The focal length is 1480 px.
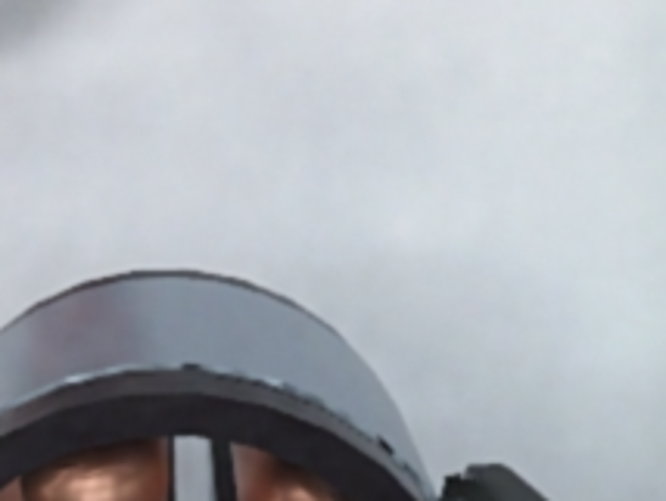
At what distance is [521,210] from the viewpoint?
0.168 metres

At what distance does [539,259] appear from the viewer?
17.0 cm

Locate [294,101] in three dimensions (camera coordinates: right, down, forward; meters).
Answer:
(-0.004, -0.016, 0.162)

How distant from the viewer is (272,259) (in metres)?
0.166

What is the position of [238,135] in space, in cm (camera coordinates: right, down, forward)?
(-1.0, -1.3, 16.2)

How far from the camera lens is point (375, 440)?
0.083m

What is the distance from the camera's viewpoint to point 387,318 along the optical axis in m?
0.169

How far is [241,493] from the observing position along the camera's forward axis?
83 millimetres

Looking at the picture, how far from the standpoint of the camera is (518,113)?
0.165 m

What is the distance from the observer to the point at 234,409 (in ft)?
0.255

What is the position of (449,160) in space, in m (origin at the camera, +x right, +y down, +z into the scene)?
(0.013, -0.010, 0.165)

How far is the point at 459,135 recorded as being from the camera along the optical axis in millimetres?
165
